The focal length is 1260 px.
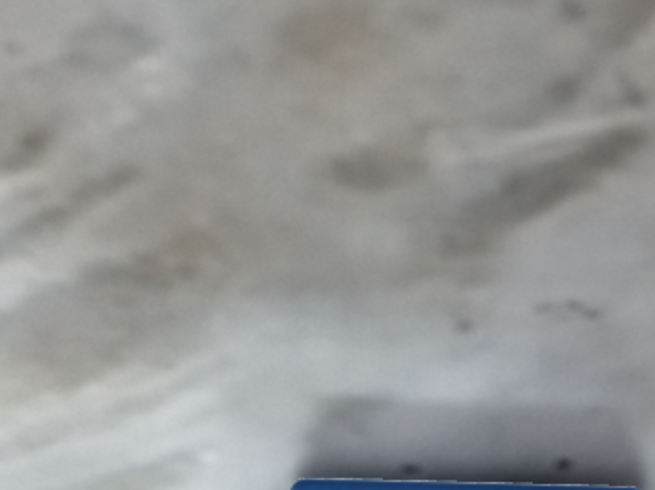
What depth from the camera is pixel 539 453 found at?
9.6cm

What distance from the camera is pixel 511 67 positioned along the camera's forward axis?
0.08 meters

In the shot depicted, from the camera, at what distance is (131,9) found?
79 mm

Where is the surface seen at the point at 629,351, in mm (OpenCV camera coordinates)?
(22, 8, 90)

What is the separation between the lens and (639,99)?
0.08 metres

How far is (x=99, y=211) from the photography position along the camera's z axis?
88mm

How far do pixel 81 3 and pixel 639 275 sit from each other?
0.04 meters

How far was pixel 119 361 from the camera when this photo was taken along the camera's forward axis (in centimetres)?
9.5

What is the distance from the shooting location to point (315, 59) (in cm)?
8.0

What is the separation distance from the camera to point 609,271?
0.09 m

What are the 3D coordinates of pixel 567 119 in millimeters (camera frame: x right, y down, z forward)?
(16, -8, 80)

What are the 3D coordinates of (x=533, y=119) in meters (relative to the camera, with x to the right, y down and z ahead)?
(0.013, -0.008, 0.080)

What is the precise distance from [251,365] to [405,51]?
0.093 feet

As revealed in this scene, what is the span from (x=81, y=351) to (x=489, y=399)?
3.0 cm

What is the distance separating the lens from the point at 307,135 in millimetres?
83

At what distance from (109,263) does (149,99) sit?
0.045 ft
